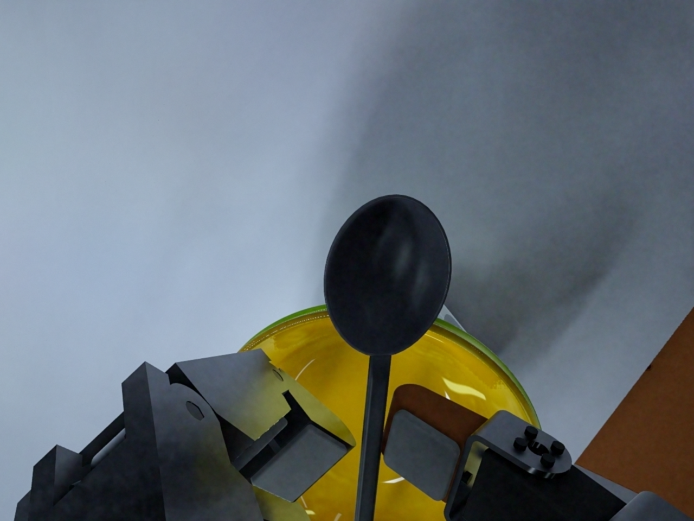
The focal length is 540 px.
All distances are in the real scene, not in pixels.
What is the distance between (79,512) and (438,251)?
11.8 centimetres

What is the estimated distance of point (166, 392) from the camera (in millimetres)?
105

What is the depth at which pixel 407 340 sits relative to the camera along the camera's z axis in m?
0.178

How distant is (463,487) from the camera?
0.176 m

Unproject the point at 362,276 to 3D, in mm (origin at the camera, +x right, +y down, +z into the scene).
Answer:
(5, 5, 183)

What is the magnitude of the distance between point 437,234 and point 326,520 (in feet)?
0.602

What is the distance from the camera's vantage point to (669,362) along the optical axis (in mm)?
785

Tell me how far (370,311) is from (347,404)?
0.346ft

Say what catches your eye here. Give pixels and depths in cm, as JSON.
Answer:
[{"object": "black spoon", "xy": [371, 300], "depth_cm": 18.5}]

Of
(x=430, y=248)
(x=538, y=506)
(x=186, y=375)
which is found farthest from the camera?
(x=430, y=248)

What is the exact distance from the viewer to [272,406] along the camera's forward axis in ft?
0.479

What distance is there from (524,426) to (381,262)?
0.226ft

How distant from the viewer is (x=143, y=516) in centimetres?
8.0

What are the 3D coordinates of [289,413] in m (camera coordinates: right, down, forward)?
(-0.018, 0.048, 0.171)

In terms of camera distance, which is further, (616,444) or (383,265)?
(616,444)

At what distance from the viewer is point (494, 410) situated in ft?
0.802

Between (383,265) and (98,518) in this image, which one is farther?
(383,265)

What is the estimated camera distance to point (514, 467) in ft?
0.521
